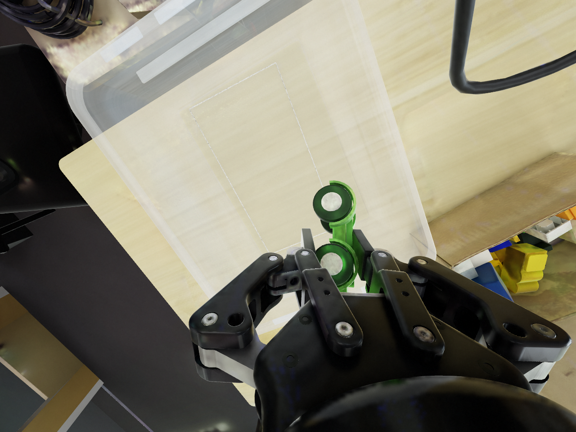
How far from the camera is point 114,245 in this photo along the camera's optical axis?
4.397 ft

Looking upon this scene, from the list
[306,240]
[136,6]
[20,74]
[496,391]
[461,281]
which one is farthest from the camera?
[20,74]

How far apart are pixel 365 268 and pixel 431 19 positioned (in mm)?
348

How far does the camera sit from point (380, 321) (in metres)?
0.082

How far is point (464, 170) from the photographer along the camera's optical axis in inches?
13.31

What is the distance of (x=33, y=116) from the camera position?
2.135 feet

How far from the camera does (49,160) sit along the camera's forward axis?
69.3 centimetres

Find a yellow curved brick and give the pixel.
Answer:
(525, 279)

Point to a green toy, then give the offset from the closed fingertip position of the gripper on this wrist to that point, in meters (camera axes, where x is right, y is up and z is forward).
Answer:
[337, 204], offset (0.003, 0.027, -0.011)

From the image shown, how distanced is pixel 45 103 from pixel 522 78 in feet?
3.350

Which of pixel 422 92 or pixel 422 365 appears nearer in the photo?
pixel 422 365

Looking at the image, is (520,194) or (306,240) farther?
(520,194)

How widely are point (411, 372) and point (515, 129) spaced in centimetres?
42.6

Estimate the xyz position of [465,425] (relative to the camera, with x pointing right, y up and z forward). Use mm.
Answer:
(26, -30, 31)

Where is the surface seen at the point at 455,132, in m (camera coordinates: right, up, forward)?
(0.248, 0.124, 0.321)

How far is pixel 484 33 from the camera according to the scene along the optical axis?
281mm

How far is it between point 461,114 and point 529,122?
3.92 inches

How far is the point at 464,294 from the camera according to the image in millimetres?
96

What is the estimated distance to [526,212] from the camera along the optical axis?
27.1cm
